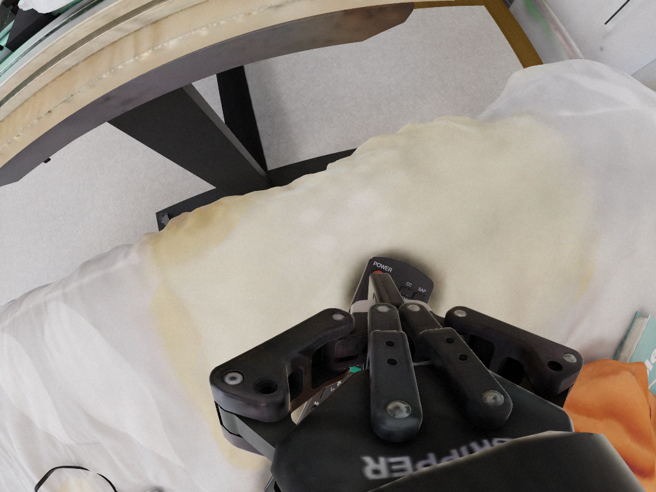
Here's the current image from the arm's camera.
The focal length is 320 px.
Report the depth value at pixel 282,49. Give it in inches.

10.0 in

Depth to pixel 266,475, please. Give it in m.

0.209 m

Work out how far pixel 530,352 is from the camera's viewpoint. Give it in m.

0.090 m

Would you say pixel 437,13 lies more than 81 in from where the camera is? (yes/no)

no

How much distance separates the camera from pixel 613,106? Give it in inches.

8.9 in

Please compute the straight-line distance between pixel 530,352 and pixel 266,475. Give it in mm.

226 mm

